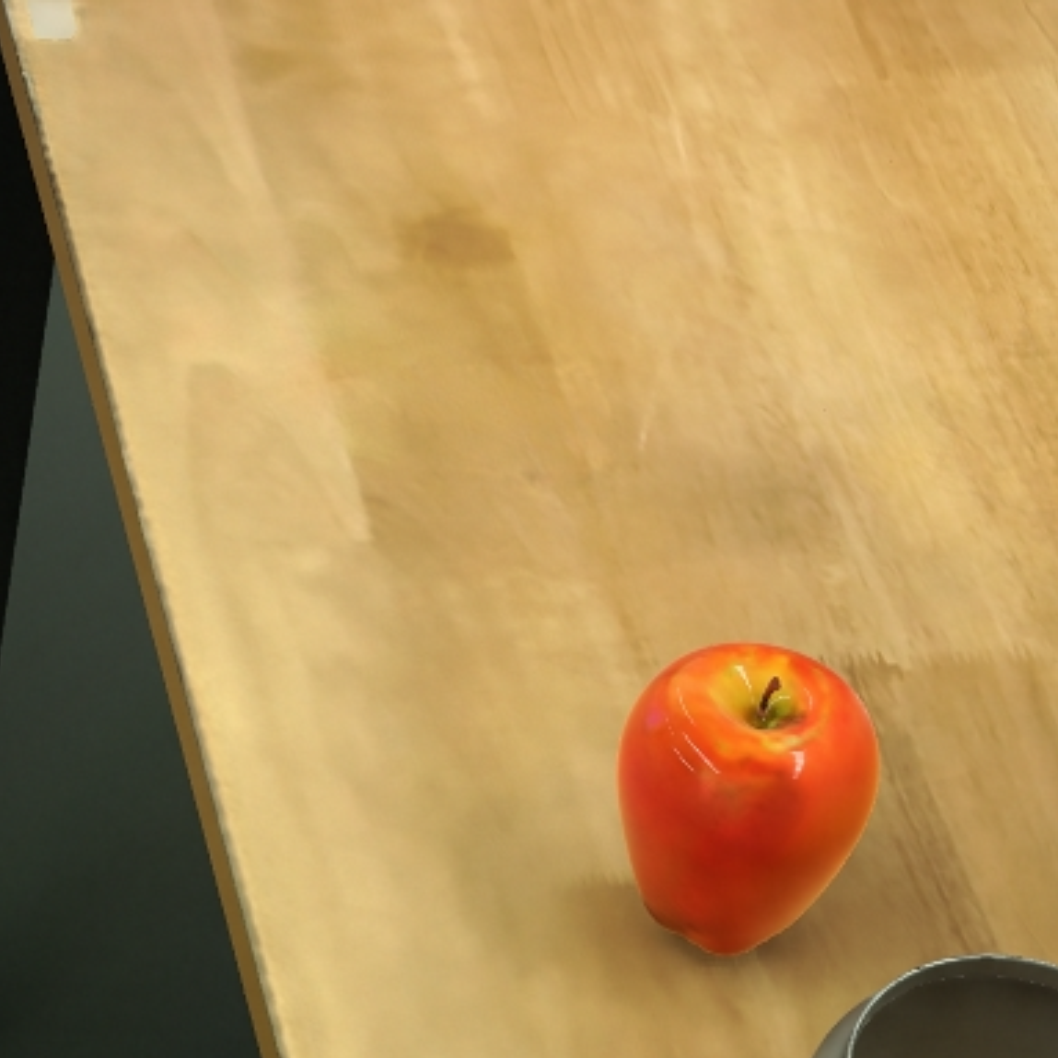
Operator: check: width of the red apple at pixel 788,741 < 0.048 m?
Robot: No.
